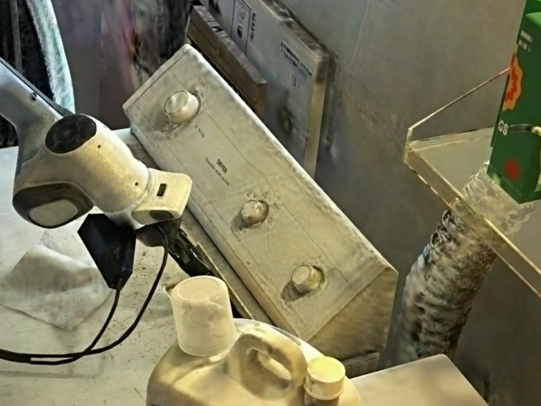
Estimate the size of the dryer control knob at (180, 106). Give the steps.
True span ≈ 5.7 cm
Edge pixels: (169, 118), (192, 95)
Span in pixels = √((192 - 169)² + (118 - 95)²) = 33 px
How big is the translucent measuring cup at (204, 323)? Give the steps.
True span ≈ 8.8 cm
Edge pixels: (195, 276), (210, 355)
Span in pixels = √((210 - 195)² + (355 - 276)²) = 80 px
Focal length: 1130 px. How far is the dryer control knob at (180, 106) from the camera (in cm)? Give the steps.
Distance = focal length × true span / span in pixels = 1130 × 5.7 / 33 = 195.2 cm
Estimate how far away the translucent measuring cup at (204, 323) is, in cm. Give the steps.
Distance = focal length × true span / span in pixels = 1130 × 8.8 / 80 = 124.3 cm
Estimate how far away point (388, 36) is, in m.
2.017
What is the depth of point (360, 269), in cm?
161.3
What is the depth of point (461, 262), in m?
1.646
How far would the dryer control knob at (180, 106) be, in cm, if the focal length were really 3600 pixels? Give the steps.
Distance = focal length × true span / span in pixels = 3600 × 5.7 / 33 = 621.8 cm
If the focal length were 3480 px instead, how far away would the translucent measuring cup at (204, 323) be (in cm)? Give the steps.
Distance = focal length × true span / span in pixels = 3480 × 8.8 / 80 = 382.8 cm
